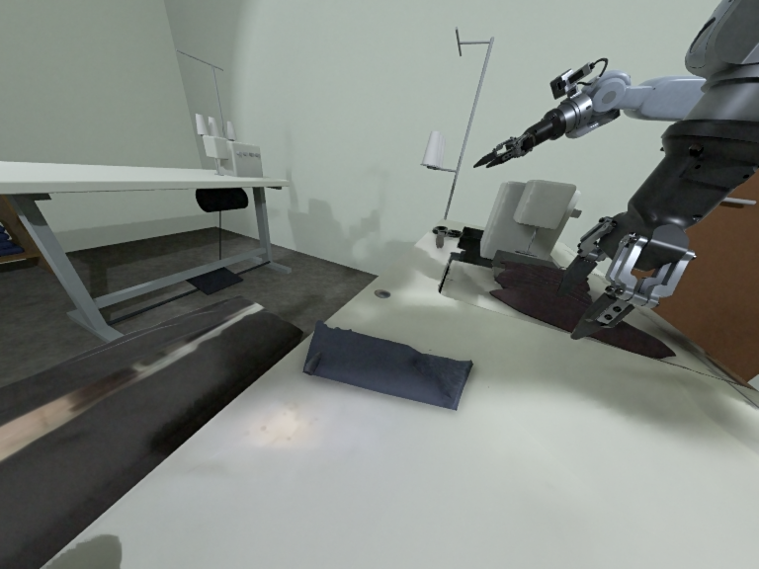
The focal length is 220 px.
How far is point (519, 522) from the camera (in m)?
0.134
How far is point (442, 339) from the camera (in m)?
0.274
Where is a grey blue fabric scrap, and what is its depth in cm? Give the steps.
Position in the image: (428, 387)
Opposite edges: (309, 346), (464, 387)
Size in the image = sqrt((464 - 309)**2 + (387 - 346)**2) = 160 px
Real size ~ 15.4 cm
Depth = focal length * real size / size in the image = 220 * 15.4 / 160 = 21.2 cm
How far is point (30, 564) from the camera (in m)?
0.466
